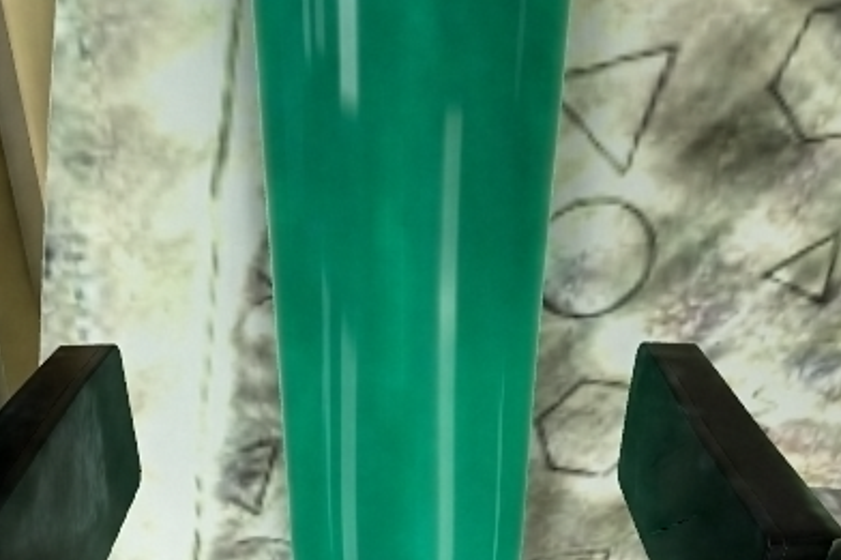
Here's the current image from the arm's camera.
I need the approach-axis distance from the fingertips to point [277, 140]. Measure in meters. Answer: 0.024 m
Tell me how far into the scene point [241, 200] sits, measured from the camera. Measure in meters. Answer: 0.141 m
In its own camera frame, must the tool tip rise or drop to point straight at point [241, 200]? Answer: up
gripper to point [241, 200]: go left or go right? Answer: left
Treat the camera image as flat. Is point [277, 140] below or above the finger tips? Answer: above
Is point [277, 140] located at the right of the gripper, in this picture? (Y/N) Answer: N
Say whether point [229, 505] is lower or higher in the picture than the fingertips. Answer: lower
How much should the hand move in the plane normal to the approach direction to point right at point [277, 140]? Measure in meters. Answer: left: 0.015 m, up: 0.028 m
